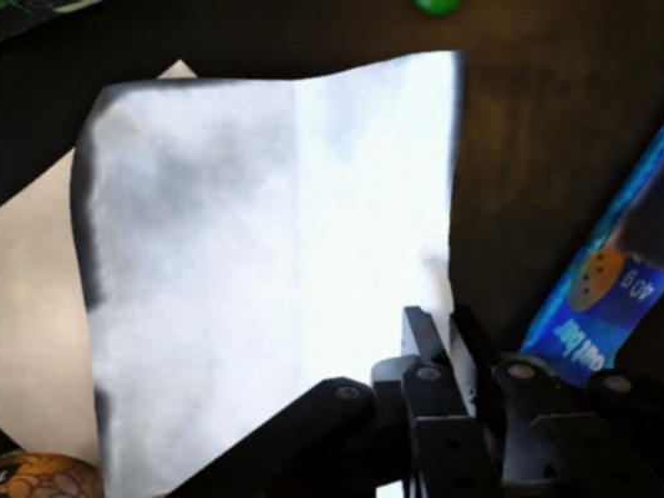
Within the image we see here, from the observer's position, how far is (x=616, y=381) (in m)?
0.119

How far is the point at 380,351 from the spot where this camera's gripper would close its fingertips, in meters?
0.035

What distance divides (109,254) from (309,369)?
0.090 meters

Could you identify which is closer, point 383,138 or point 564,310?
point 383,138

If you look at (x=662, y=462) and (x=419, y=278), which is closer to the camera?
(x=662, y=462)

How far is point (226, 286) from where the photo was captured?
0.765 ft

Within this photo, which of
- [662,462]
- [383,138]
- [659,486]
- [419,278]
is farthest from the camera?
[383,138]

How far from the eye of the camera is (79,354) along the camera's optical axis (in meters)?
0.244

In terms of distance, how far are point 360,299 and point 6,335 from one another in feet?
0.497

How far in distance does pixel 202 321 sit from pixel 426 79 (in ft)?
0.427

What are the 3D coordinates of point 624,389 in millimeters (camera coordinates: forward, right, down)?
(117, 60, 29)

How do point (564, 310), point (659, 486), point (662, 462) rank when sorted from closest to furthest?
1. point (659, 486)
2. point (662, 462)
3. point (564, 310)

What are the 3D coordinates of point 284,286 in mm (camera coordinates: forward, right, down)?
(229, -19, 15)

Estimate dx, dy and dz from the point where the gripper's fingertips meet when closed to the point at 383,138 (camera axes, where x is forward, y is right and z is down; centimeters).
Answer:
(2.3, -1.3, -6.4)

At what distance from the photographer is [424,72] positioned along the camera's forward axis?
0.578ft

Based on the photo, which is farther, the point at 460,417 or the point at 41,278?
the point at 41,278

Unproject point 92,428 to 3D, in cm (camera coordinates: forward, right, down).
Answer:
(25.0, -10.5, 7.9)

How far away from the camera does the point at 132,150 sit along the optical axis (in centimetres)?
21.3

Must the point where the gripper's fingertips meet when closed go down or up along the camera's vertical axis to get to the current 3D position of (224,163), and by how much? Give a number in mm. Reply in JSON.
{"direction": "up", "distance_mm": 60}

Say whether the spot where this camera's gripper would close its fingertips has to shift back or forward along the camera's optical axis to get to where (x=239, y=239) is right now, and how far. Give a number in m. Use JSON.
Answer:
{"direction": "forward", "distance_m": 0.060}

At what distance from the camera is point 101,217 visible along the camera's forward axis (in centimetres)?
21.2

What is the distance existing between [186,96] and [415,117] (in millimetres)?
88

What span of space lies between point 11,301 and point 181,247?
78 millimetres

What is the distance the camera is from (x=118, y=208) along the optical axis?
21.3 cm

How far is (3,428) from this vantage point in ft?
0.808

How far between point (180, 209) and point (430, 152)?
0.104 meters

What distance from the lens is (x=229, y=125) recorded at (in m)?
0.217
